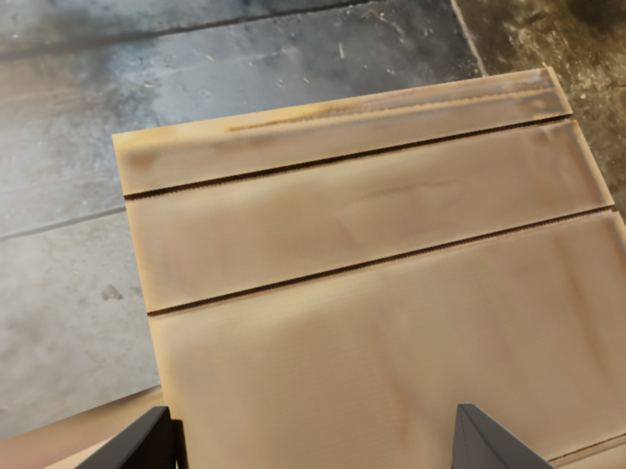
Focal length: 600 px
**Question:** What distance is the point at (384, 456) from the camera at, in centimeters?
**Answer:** 12.0 cm

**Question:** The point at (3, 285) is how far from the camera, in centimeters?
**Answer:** 49.1 cm

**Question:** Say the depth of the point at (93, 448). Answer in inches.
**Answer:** 7.0 in

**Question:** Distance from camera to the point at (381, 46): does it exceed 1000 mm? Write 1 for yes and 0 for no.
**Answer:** 0

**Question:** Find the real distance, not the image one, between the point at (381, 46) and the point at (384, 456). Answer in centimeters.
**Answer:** 59.1 cm

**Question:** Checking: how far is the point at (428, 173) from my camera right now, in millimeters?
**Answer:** 145 mm

